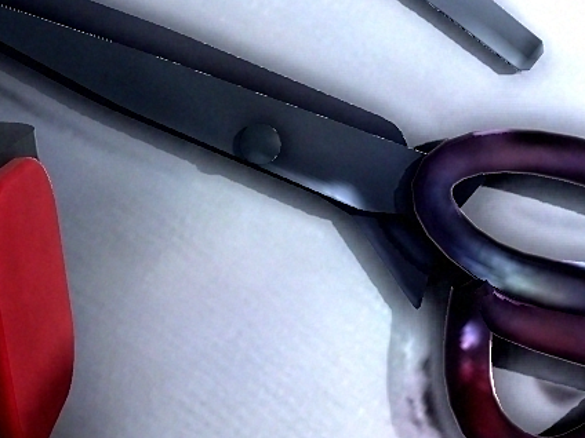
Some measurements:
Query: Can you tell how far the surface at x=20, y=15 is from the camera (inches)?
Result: 10.0 in
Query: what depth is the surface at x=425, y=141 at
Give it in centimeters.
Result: 24.9 cm
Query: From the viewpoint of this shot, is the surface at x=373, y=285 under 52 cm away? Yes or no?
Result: yes
